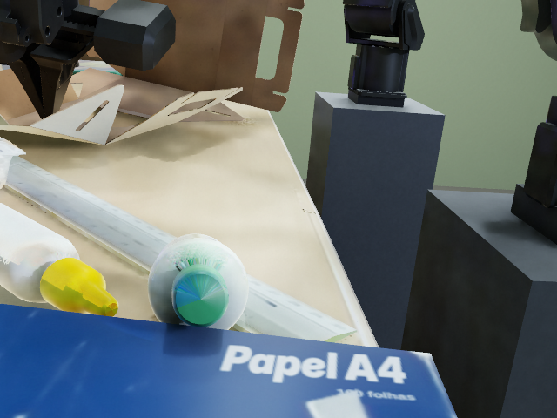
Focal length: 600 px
Judging from the image, how far is the ruler at [91, 220] from pixel [460, 211], in inches? around 8.3 in
Report the depth value at the ruler at [91, 220]. Give it in inches. around 10.8 in
How far does the camera sit from pixel [357, 362], in inches? around 5.6 in
Need the farther of pixel [104, 48] and pixel [305, 394] from the camera. pixel [104, 48]
How far is pixel [357, 362] away from pixel [182, 49], in inches? around 20.0 in
From this vantage point, how far off is pixel [191, 291], in inches? around 5.5 in
Pixel [261, 402]: more than 12 in from the lens or not? Return a boolean. false
